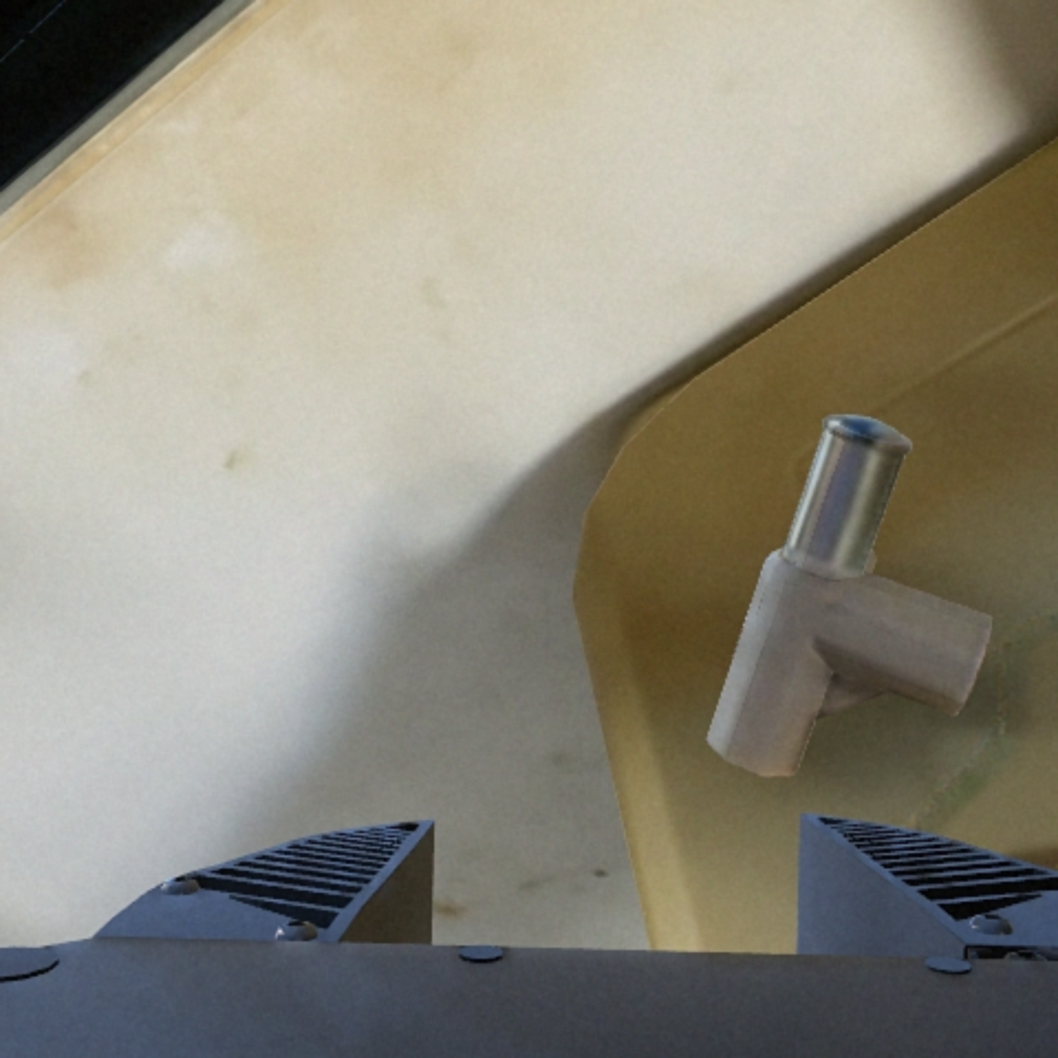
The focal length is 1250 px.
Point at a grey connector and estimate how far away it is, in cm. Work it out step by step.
Position in the image: (796, 620)
Edge pixels: (758, 577), (984, 653)
Size in the image = √((984 − 758)² + (653 − 577)²) = 238 px
Real size ≈ 5.8 cm
Distance = focal length × real size / size in the image = 1250 × 5.8 / 238 = 30.5 cm
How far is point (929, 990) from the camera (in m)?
0.06
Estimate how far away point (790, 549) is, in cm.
32.0
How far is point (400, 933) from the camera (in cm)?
14.5
